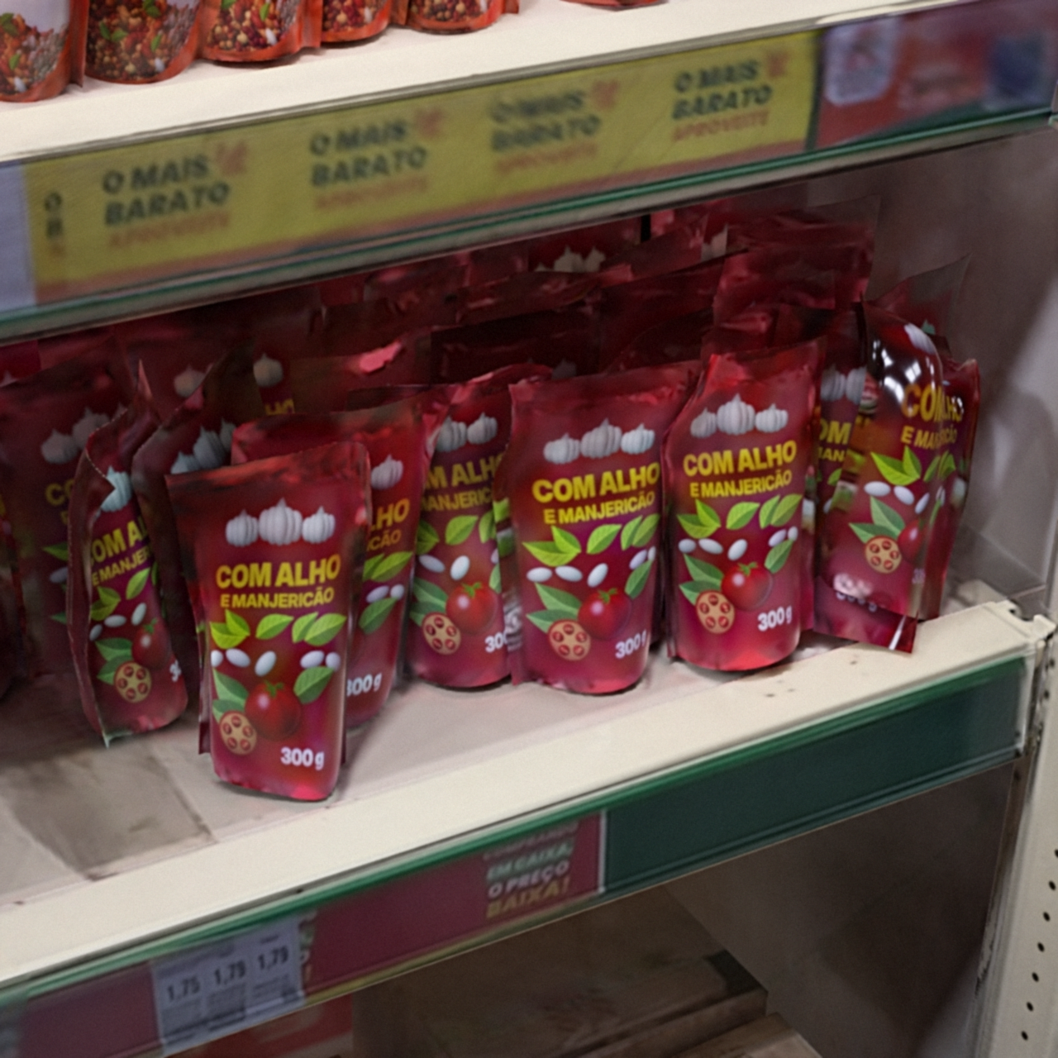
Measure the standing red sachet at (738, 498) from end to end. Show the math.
True span ≈ 17.6 cm
Endpoints: (730, 670), (746, 351)
Span in pixels = √((746 - 730)² + (670 - 351)²) = 319 px
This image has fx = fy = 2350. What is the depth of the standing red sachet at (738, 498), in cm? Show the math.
Distance = focal length · true span / span in pixels = 2350 · 17.6 / 319 = 129.7 cm
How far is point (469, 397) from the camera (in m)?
1.23
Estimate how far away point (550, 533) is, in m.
1.24
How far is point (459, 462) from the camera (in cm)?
124.3
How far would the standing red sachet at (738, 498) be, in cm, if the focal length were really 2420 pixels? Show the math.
Distance = focal length · true span / span in pixels = 2420 · 17.6 / 319 = 133.5 cm
